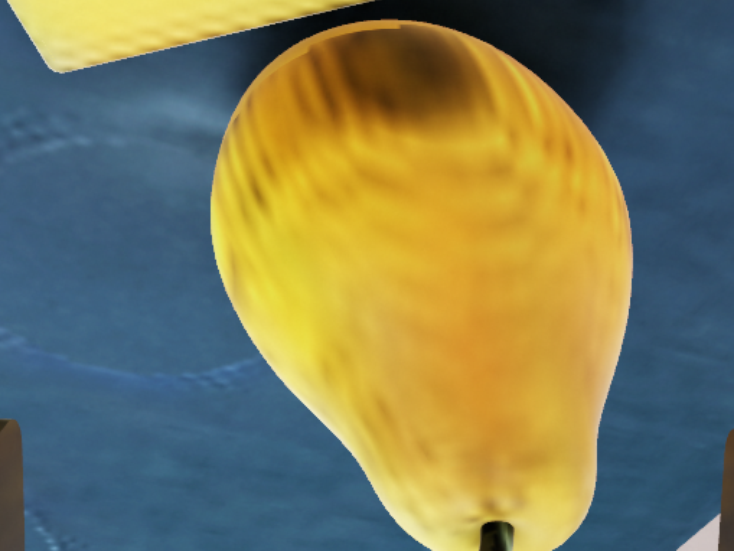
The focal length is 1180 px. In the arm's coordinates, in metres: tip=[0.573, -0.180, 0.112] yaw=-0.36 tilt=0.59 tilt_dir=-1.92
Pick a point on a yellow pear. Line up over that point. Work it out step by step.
Yellow pear: pixel (473, 250)
Where the gripper would land: (380, 187)
Error right in the image ≈ 0.015 m
Error up in the image ≈ -0.002 m
Image right, in the arm's axes = (cos(yaw), sin(yaw)) = (cos(-0.36), sin(-0.36)) = (0.936, -0.352)
Image up, in the arm's axes = (-sin(yaw), cos(yaw)) = (0.352, 0.936)
Move = error right * image right + error up * image up = 0.015 * (0.936, -0.352) + (-0.002) * (0.352, 0.936) = (0.013, -0.007) m
Target = tip + move = (0.573, -0.180) + (0.013, -0.007) = (0.586, -0.187) m
Length of the move = sqrt(0.013^2 + (-0.007)^2) = 0.015 m
Lined up already (within 0.02 m)? 0.015 < 0.02, so yes
